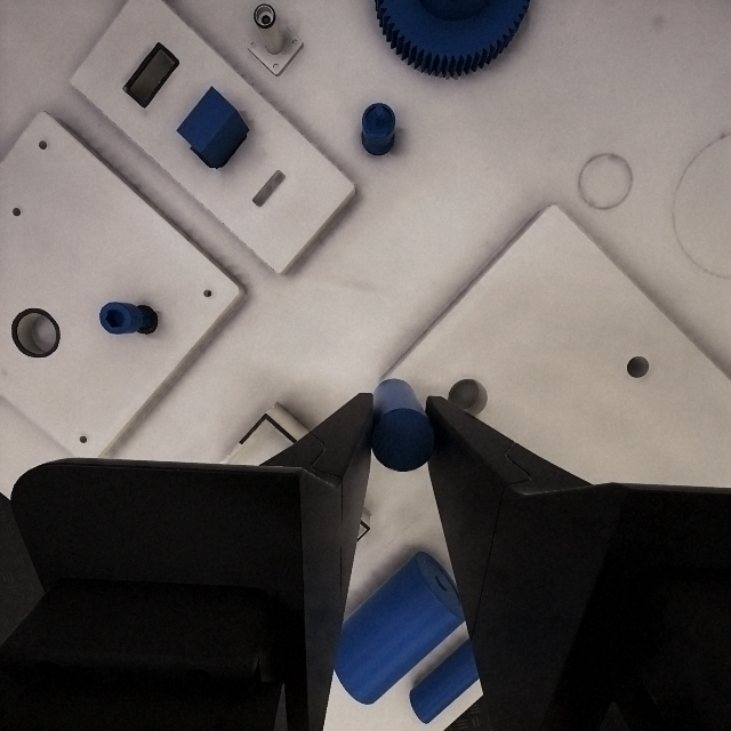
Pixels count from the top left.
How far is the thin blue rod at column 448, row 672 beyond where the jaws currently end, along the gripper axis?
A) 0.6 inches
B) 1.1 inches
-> A
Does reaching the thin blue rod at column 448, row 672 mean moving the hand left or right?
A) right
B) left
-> A
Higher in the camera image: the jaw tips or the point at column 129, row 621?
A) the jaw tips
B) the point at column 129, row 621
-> A
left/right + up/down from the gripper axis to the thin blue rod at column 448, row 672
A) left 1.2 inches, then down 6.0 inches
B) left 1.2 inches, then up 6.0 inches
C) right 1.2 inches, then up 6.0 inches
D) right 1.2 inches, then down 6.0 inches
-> D
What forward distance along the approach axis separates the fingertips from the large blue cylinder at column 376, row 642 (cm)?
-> 0.6 centimeters
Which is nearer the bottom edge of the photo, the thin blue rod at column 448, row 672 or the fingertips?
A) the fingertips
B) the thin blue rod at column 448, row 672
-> B
